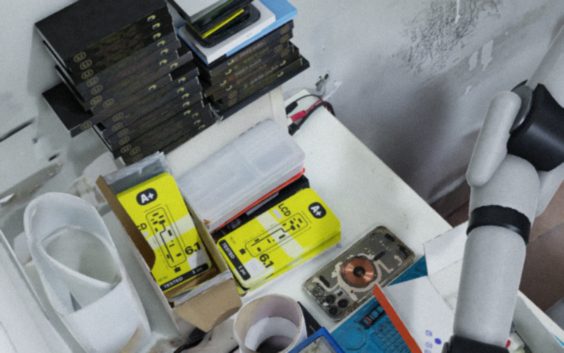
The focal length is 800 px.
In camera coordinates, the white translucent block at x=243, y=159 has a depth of 4.0 ft.
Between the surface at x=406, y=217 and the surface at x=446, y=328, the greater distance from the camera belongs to the surface at x=406, y=217.
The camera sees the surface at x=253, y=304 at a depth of 3.4 ft.
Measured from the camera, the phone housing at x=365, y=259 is 3.9 ft away.
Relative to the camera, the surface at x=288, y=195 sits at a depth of 4.0 ft.
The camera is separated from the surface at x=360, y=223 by 4.0 ft.
